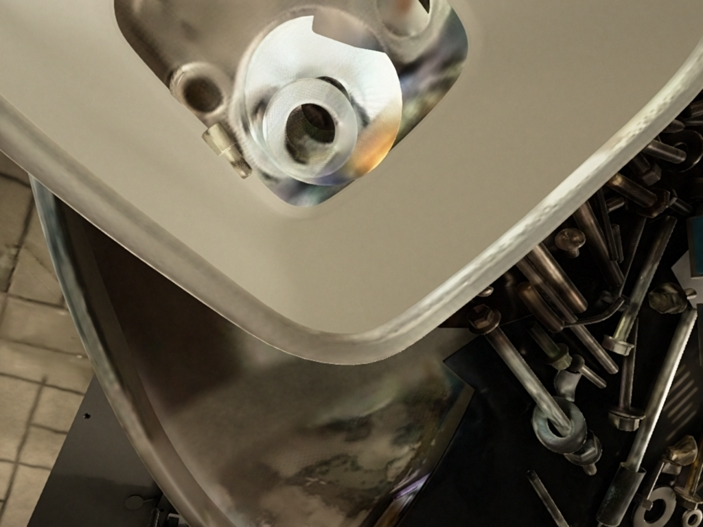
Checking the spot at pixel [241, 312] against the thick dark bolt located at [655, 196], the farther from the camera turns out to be the thick dark bolt located at [655, 196].
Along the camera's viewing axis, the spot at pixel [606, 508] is 19 cm out.
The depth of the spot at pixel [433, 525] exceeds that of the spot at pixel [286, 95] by 7 cm.
